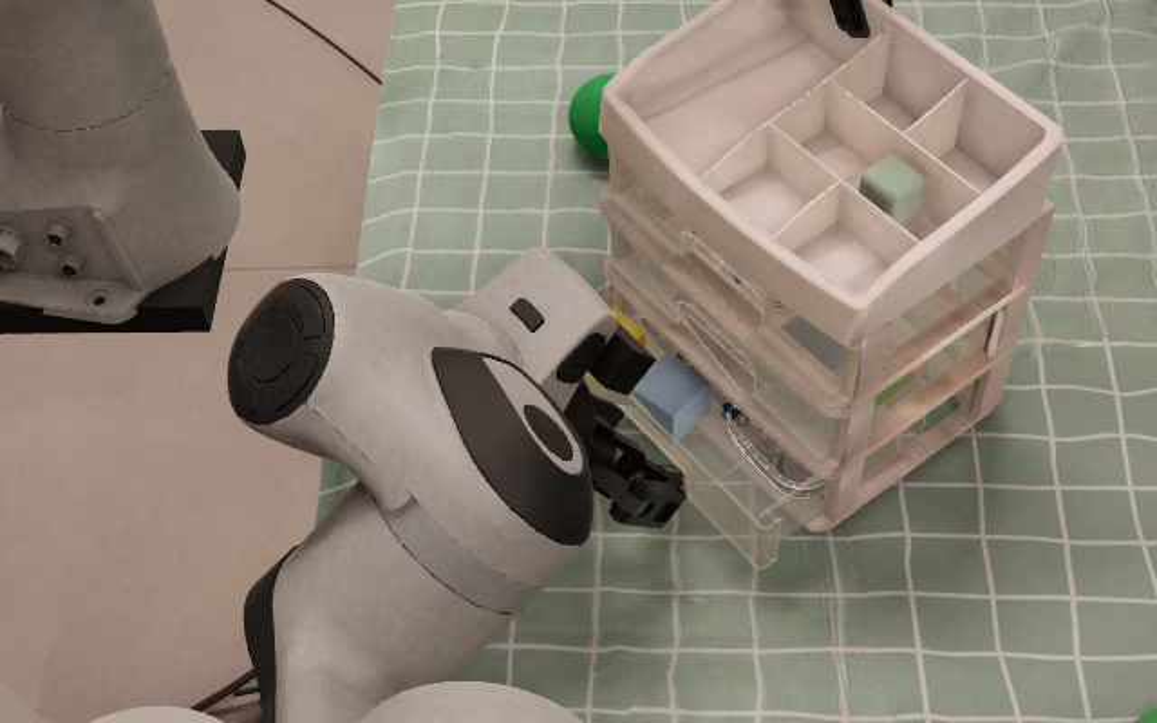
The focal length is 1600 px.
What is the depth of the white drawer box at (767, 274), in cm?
93.8
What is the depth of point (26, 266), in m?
1.088
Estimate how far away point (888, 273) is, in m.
0.817
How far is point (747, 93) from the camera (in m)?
0.944
